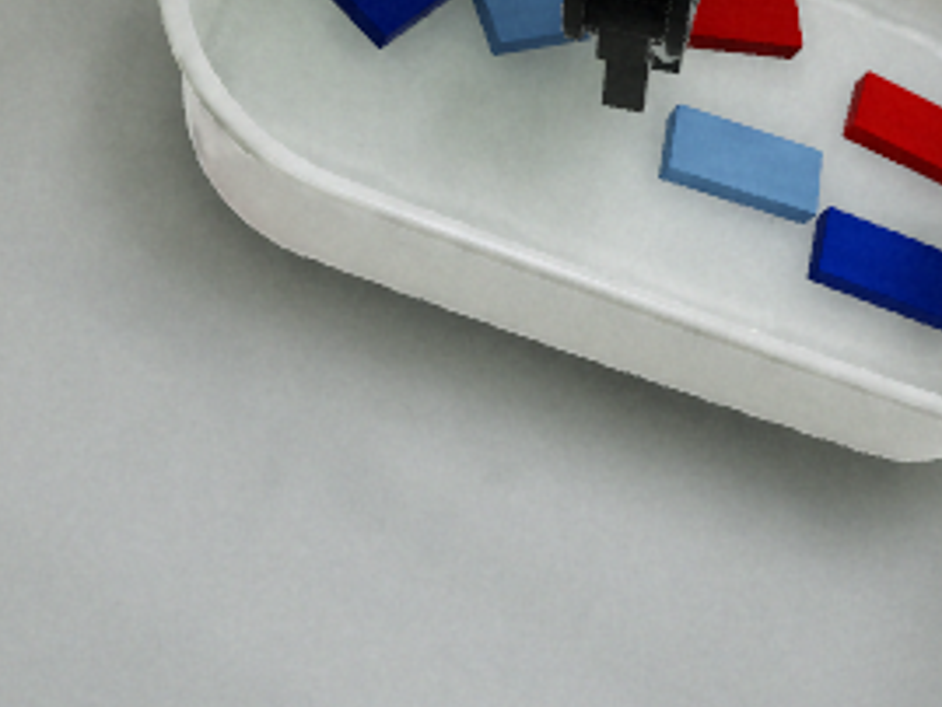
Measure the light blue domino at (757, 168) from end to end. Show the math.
Physical size ≈ 4.3 cm
Edge pixels: (665, 140), (819, 188)
Size in pixels = sqrt((819 - 665)^2 + (188 - 140)^2) = 161 px
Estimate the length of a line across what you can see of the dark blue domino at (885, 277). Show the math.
Physical size ≈ 2.1 cm
Edge pixels: (875, 305), (902, 234)
Size in pixels = sqrt((902 - 875)^2 + (305 - 234)^2) = 76 px
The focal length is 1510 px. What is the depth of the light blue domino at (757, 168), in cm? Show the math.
Depth = focal length * physical size / size in pixels = 1510 * 4.3 / 161 = 40.3 cm
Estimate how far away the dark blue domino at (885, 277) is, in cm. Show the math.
Depth = focal length * physical size / size in pixels = 1510 * 2.1 / 76 = 41.7 cm
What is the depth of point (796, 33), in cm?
41.3
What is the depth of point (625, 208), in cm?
38.0
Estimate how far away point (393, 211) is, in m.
0.291
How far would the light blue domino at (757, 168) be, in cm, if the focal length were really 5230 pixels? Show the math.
Depth = focal length * physical size / size in pixels = 5230 * 4.3 / 161 = 139.7 cm
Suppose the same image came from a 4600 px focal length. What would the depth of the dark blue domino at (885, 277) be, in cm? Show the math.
Depth = focal length * physical size / size in pixels = 4600 * 2.1 / 76 = 127.1 cm
